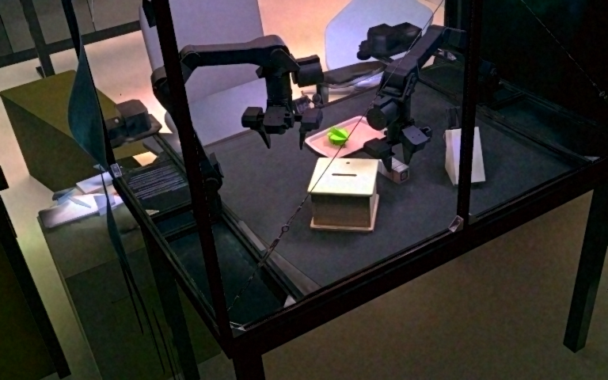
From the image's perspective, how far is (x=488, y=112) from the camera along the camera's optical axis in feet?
6.492

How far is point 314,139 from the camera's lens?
6.407ft

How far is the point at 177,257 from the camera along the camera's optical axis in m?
1.566

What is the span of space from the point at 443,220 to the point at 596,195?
559 millimetres

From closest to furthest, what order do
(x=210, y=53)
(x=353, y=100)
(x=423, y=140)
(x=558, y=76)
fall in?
(x=210, y=53), (x=423, y=140), (x=558, y=76), (x=353, y=100)

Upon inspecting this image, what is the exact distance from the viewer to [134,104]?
204.7 cm

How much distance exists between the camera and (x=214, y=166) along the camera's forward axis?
1.577 metres

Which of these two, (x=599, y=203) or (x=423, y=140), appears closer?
(x=423, y=140)

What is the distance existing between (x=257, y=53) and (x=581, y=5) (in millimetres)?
941

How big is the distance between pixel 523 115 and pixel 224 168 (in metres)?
0.891

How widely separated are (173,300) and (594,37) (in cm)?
139.4

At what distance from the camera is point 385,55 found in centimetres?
235.2

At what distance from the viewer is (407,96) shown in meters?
1.575

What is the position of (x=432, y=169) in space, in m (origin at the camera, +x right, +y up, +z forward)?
(0.342, 0.054, 1.781)

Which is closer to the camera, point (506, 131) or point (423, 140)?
point (423, 140)

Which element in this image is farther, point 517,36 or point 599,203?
point 517,36

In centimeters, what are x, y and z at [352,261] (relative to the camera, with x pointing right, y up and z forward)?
(10.9, -16.1, 150.3)

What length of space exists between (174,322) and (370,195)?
2.828ft

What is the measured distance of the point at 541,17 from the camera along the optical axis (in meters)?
1.994

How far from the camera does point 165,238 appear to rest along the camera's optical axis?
1.603m

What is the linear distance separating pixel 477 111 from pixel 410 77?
527mm

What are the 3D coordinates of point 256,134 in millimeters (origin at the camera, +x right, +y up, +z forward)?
(-144, 165, 2013)

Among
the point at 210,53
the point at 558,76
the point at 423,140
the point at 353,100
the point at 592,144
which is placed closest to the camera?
the point at 210,53
